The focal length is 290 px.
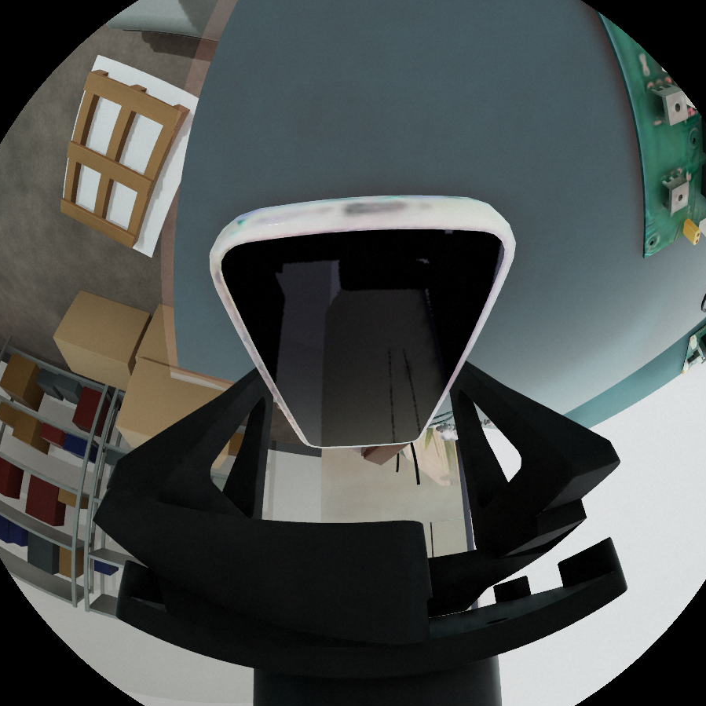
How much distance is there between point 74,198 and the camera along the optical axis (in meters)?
0.574

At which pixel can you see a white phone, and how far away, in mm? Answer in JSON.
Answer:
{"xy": [423, 279], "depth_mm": 67}

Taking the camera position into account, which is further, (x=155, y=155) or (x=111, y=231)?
(x=111, y=231)

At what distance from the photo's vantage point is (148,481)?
0.045 metres

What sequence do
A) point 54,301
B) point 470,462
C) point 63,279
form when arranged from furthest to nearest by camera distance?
point 54,301 > point 63,279 > point 470,462

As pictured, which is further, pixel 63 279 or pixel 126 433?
pixel 63 279

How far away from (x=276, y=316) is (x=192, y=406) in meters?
1.091

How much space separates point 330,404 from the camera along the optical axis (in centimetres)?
12.5

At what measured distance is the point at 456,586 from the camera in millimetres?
64

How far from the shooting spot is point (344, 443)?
176 millimetres

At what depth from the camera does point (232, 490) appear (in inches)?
3.67

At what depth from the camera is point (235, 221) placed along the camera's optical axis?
0.185 ft

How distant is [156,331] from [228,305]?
1.261 meters

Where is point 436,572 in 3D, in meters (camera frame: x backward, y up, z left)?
(-0.068, -0.068, -0.025)

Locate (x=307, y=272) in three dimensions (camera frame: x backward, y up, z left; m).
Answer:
(-0.065, 0.019, 0.011)

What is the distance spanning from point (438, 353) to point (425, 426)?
0.076 metres

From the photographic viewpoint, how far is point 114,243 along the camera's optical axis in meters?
0.799

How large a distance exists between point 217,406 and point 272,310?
3.3 cm
